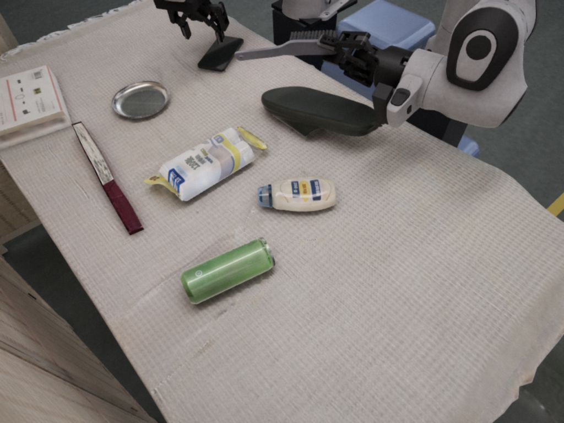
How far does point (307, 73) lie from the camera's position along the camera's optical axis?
3.265ft

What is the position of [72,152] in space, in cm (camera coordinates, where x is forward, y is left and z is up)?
(85.1, 45.5, 12.9)

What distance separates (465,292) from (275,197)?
14.05 inches

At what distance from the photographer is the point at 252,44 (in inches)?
42.61

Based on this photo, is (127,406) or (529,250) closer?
(529,250)

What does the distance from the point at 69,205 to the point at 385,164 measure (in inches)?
25.00

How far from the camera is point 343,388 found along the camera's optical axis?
555mm

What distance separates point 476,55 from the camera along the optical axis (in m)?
0.550

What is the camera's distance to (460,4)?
30.78 inches

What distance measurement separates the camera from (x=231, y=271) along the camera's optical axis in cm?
61.2

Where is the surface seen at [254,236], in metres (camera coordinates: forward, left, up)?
(0.711, 0.051, -0.045)

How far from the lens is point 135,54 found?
106.8 cm

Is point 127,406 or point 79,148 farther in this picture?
point 127,406

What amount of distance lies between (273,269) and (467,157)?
0.474m

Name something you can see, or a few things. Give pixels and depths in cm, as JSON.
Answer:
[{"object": "green can", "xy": [247, 258], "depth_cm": 62.1}, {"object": "dark green slipper", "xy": [349, 114], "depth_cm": 78.5}, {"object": "dark red case", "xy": [129, 223], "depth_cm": 72.2}, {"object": "mayonnaise bottle", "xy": [305, 191], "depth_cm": 71.6}, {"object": "dish", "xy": [145, 96], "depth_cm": 95.6}, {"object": "black smartphone", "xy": [232, 45], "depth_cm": 106.6}]

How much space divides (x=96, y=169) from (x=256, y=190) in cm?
33.0

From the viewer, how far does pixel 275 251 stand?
690 mm

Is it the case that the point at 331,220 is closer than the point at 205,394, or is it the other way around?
the point at 205,394
